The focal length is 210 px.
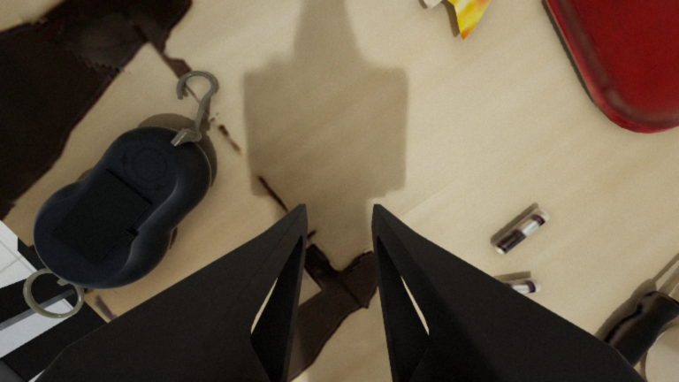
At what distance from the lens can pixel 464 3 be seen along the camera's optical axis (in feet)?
0.421

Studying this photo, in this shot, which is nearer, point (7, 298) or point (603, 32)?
point (603, 32)

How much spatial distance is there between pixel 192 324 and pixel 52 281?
63.6 centimetres

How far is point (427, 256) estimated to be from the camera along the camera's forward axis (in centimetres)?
5.2

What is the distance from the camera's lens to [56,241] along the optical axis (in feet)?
0.393

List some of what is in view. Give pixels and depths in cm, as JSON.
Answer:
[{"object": "battery", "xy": [519, 236], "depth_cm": 15.7}, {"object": "black luggage scale", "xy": [156, 162], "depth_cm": 11.9}]

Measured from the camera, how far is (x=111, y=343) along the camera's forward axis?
0.029 m

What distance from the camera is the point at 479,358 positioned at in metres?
0.029

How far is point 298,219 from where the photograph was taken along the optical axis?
3.18 inches

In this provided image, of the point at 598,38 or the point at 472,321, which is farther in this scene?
the point at 598,38

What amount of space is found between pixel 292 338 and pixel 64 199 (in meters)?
0.149

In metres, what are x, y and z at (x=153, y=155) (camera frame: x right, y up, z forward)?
(-0.103, 0.020, 0.118)

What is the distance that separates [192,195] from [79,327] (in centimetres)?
52.3

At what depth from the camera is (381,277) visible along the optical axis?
0.273 feet

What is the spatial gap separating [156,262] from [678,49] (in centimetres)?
33.2

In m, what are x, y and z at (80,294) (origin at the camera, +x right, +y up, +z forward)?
(-0.165, -0.066, 0.136)

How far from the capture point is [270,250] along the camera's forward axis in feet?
0.178

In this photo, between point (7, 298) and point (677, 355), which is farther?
point (7, 298)
